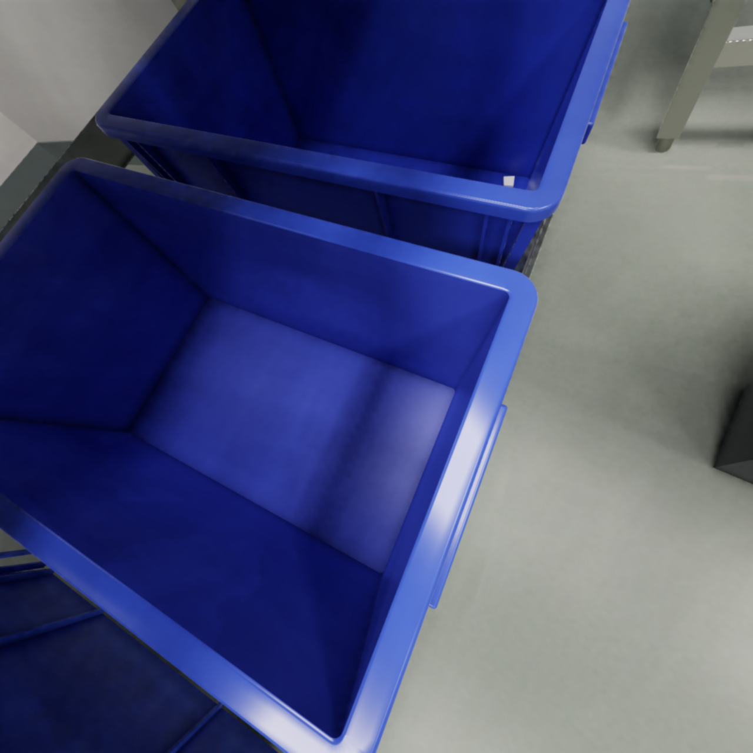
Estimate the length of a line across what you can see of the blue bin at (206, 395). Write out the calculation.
Real span ~ 34.2 cm
Opposite edges: (167, 660), (285, 210)
Apparent span = sqrt((285 - 167)**2 + (660 - 210)**2) = 465 px
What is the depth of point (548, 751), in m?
0.443
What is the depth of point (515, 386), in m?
0.629
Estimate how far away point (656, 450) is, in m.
0.523
